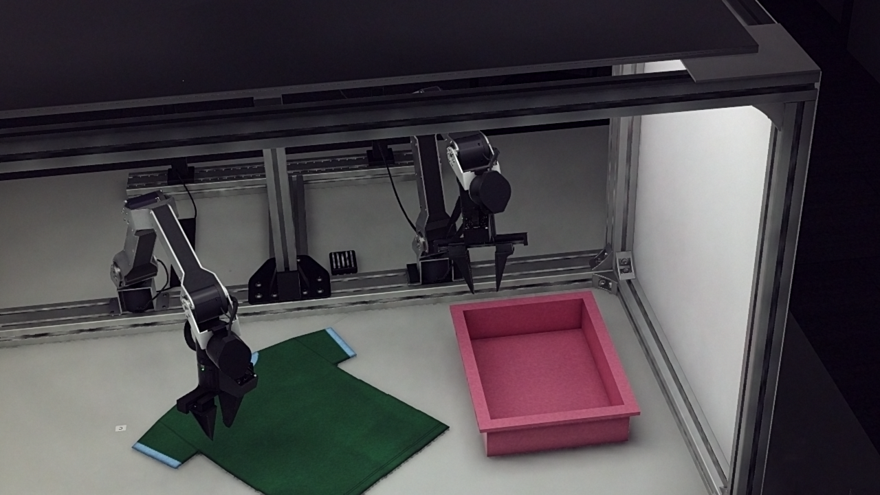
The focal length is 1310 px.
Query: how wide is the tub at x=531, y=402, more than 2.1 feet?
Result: no
